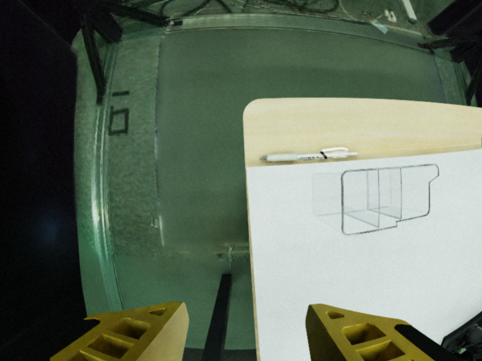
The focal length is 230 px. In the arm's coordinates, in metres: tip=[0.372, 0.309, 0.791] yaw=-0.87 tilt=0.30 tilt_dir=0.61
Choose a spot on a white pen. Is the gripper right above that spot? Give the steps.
White pen: at (279, 157)
Where the gripper would land: (245, 188)
Error right in the picture: about 0.045 m
Error up in the picture: about 0.078 m
Picture right, in the arm's axes = (cos(yaw), sin(yaw)) = (cos(-0.87), sin(-0.87)) = (0.645, -0.764)
Picture up, in the arm's axes = (-sin(yaw), cos(yaw)) = (0.764, 0.645)
Move = error right * picture right + error up * picture up = 0.045 * (0.645, -0.764) + 0.078 * (0.764, 0.645) = (0.089, 0.016) m
Target = tip + move = (0.372, 0.309) + (0.089, 0.016) = (0.461, 0.325) m
Length of the move = sqrt(0.089^2 + 0.016^2) = 0.090 m
Lined up (within 0.02 m)? 0.090 >= 0.02, so no
